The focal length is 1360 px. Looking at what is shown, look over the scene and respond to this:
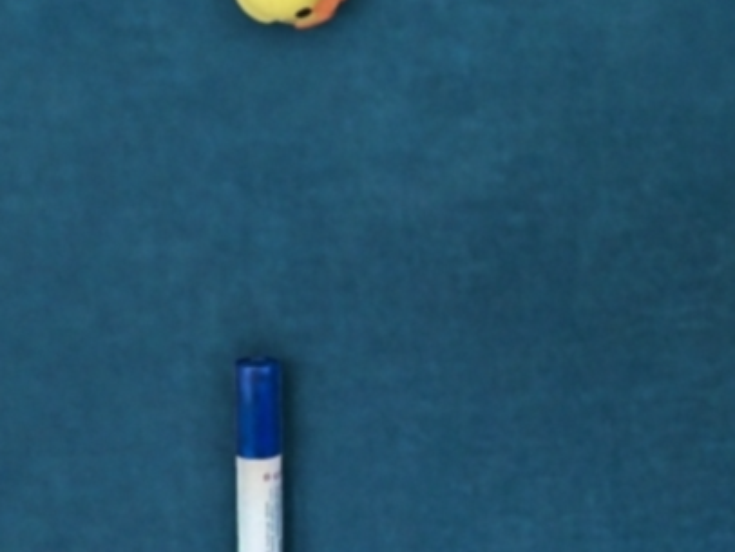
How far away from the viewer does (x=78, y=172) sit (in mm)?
431

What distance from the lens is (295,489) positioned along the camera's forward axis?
44.2 centimetres

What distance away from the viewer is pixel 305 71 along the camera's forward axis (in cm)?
41.9

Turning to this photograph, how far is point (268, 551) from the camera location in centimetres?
43.2

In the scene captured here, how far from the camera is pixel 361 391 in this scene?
43.5 centimetres

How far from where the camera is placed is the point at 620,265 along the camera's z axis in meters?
0.42

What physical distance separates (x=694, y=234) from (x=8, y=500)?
23.9cm

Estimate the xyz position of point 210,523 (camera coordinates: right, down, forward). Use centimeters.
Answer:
(-5.1, 8.2, 44.7)

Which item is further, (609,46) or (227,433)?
(227,433)

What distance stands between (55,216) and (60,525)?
4.06 inches

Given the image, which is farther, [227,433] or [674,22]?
[227,433]

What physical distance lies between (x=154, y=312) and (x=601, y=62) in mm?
161

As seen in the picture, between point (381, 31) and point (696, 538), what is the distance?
0.622 feet

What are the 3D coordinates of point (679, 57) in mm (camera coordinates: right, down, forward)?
(94, -66, 408)

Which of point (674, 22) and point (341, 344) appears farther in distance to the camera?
point (341, 344)

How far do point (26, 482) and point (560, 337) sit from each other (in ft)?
0.59

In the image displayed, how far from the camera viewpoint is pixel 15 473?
45.0 centimetres

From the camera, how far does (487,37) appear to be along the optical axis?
0.41 meters

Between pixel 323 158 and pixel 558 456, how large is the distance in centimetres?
12.1

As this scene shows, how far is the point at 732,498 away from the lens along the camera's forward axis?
0.43 m

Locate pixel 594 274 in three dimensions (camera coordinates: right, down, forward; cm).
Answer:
(7.1, -0.1, 42.1)
